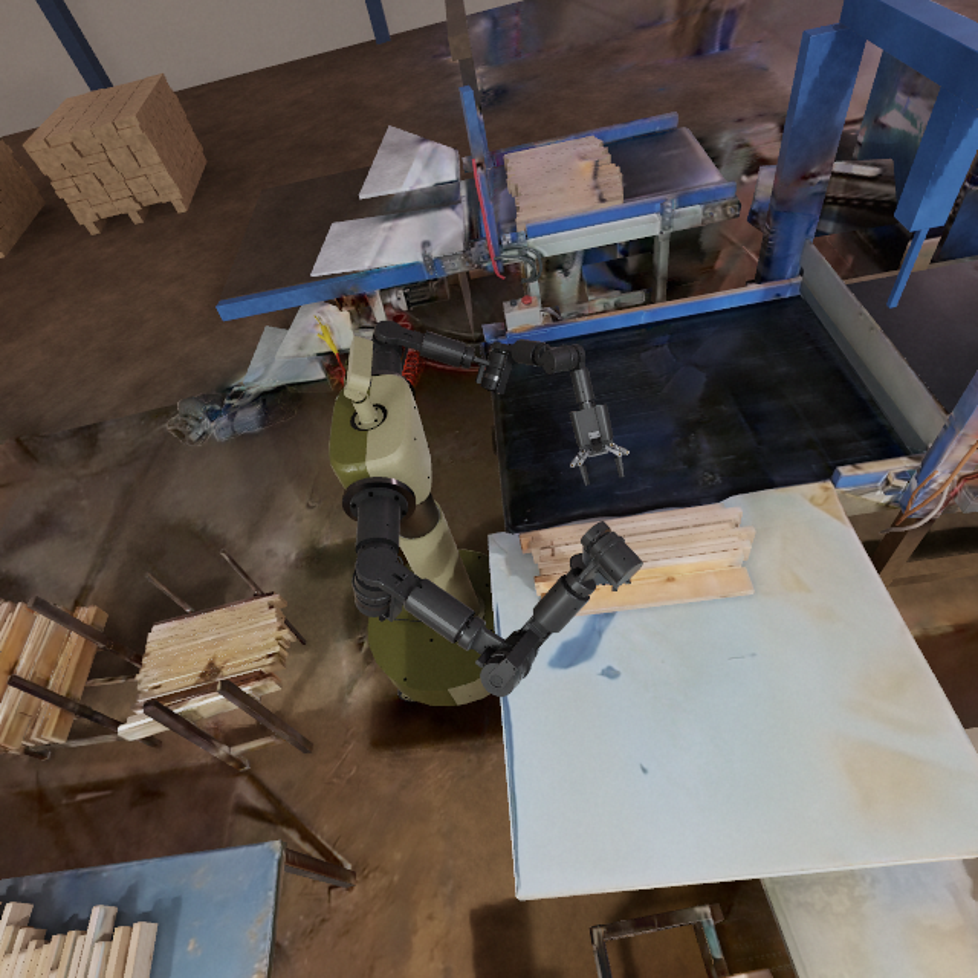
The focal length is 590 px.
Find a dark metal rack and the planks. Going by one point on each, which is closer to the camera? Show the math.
Dark metal rack: pixel (93, 633), depth: about 219.1 cm
Planks: pixel (535, 184), depth: about 283.4 cm
Depths: 219.1 < 283.4
Closer: dark metal rack
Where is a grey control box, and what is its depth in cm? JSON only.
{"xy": [517, 320], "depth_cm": 211.6}
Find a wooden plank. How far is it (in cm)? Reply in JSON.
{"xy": [645, 531], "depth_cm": 149.6}
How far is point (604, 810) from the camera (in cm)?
118.9
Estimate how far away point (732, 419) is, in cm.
177.8
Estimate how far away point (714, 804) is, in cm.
116.3
